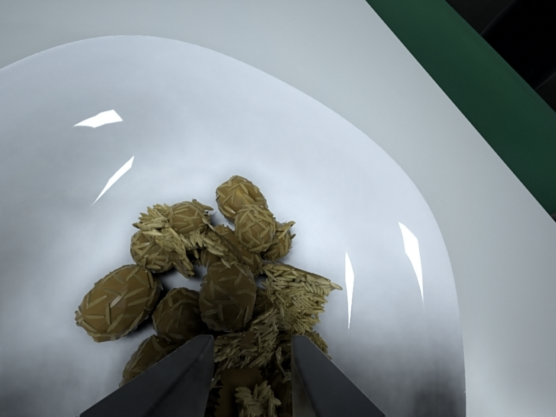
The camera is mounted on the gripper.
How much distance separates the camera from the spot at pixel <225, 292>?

9.3 cm.

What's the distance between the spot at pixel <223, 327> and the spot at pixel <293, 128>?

9.9 cm.

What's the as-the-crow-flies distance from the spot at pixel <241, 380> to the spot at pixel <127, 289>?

5.0 cm.

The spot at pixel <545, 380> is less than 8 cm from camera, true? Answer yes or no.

No.

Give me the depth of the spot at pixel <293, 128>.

13.9 cm.

